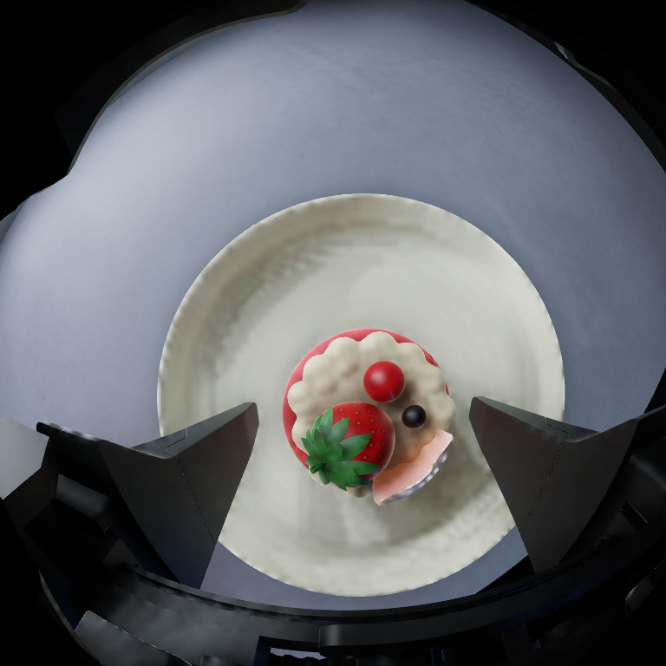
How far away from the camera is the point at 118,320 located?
0.497 ft

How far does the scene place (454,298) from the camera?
0.445ft

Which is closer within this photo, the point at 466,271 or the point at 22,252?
the point at 466,271

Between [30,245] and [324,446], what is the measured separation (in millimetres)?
371

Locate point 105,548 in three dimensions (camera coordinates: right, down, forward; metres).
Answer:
(-0.044, 0.041, 0.030)

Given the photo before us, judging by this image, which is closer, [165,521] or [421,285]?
[165,521]

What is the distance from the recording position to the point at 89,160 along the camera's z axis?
0.178m

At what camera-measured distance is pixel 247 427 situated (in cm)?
9.5

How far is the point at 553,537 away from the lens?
0.046m

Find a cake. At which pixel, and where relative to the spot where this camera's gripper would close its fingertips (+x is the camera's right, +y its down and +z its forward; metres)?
[398,406], offset (0.008, -0.009, -0.020)

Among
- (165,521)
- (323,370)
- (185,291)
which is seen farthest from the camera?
(185,291)

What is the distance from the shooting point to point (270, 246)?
0.132 metres

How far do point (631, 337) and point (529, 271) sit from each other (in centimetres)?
11.6

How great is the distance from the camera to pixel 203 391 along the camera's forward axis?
133mm

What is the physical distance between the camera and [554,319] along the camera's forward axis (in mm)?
135

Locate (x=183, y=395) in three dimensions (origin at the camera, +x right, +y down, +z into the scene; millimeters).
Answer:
(-74, 31, 125)

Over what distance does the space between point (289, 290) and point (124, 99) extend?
1.151 feet

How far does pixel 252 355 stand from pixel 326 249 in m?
0.066
